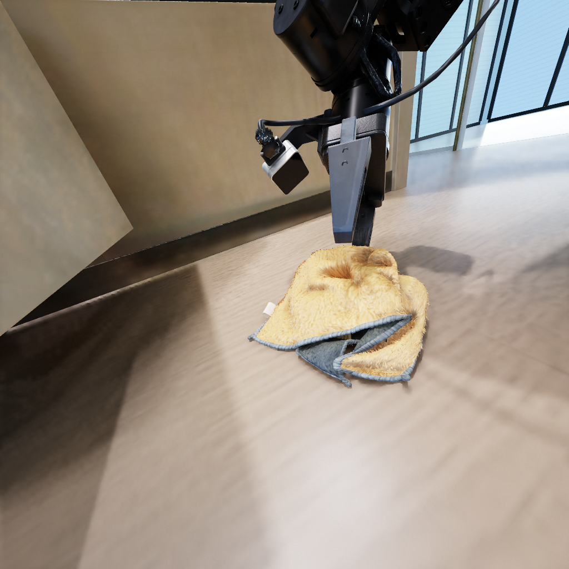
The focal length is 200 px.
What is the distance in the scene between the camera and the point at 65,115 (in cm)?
26.7

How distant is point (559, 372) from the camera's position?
123mm

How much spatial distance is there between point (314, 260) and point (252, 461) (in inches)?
6.64

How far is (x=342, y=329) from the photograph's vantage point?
0.161 m

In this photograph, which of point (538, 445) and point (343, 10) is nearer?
point (538, 445)

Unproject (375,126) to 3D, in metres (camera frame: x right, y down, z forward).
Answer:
(0.065, -0.113, 0.145)

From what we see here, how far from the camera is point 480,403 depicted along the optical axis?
119 millimetres

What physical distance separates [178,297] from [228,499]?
0.271 m

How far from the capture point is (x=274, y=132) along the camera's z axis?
431 mm

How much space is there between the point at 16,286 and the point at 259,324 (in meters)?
0.167

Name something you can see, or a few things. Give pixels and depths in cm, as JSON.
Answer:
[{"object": "orange cloth", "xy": [336, 309], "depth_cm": 17.0}]

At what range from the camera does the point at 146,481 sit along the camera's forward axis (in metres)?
0.121

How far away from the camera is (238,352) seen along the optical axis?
19.4 centimetres

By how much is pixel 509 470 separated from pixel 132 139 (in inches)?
21.48

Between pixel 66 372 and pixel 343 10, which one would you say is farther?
pixel 66 372

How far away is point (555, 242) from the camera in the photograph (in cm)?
23.3

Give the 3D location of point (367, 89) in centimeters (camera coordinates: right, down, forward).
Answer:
(7.3, -17.2, 17.9)

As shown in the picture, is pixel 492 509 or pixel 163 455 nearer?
pixel 492 509
